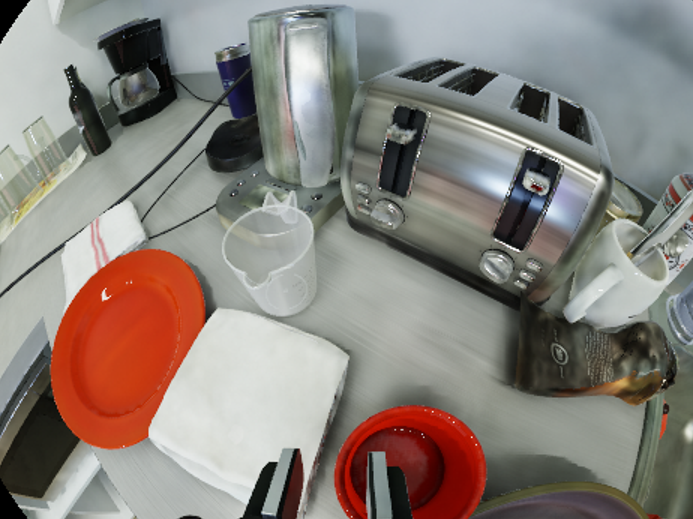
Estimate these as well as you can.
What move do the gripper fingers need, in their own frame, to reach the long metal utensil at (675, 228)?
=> Right: 35.4cm / up: 11.0cm / forward: 9.3cm.
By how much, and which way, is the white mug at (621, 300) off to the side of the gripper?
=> Right: 26.4cm.
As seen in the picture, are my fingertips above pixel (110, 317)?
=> No.
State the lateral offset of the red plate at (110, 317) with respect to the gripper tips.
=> Left: 31.5cm.
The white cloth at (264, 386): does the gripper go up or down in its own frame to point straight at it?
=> Down.
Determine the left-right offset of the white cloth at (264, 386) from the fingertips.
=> Left: 6.9cm.
